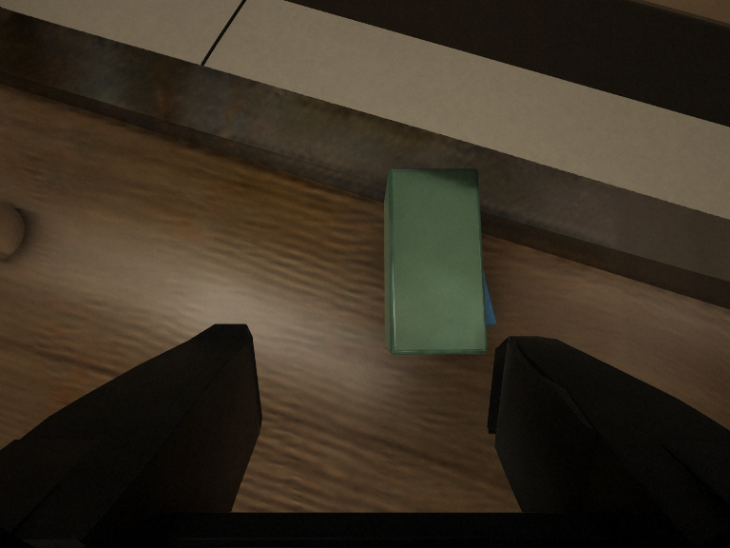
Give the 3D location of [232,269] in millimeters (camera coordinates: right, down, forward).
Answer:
(-64, -2, 175)

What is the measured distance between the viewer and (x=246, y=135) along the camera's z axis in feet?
0.610

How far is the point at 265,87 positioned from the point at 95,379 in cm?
16.6

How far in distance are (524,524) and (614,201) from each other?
0.188 metres

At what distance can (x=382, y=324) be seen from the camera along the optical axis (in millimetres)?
171

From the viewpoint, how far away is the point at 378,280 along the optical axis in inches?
6.86

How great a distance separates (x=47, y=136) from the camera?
186mm

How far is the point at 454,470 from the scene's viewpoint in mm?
160

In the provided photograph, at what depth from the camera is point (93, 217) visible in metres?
0.179

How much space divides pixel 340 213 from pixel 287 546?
15.3 cm

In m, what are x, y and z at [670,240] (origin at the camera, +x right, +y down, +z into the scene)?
(0.150, -0.017, 0.177)

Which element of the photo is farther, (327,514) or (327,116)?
(327,116)

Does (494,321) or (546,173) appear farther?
(546,173)

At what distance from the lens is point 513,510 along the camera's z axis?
0.158 meters

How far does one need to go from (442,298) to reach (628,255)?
0.123m

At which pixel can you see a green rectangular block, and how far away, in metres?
[426, 252], 0.115 metres

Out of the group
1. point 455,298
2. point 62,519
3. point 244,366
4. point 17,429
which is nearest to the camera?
point 62,519

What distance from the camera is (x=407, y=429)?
0.163 metres
